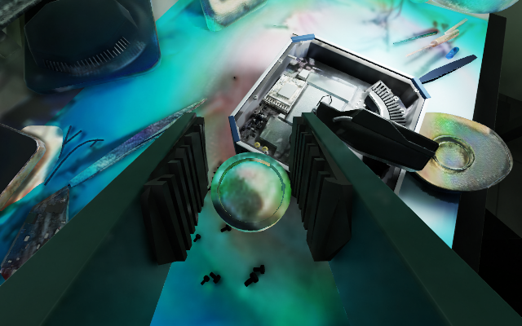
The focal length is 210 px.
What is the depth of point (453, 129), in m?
0.20
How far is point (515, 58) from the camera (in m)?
1.08
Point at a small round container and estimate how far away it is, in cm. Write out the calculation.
Location: (266, 195)
Opposite edges: (210, 192), (291, 192)
Size in the image = 291 − 210 = 81 px
Actual size ≈ 3.1 cm
Distance = focal length × actual size / size in the image = 210 × 3.1 / 81 = 8.0 cm
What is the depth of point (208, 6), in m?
0.24
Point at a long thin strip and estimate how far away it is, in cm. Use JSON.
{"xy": [121, 155], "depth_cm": 17.8}
